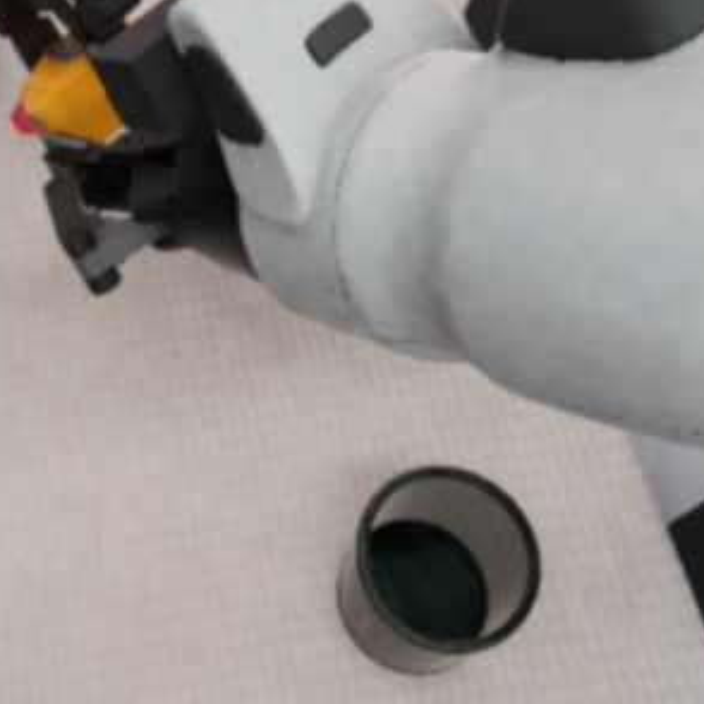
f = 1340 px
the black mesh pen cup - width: 85 mm
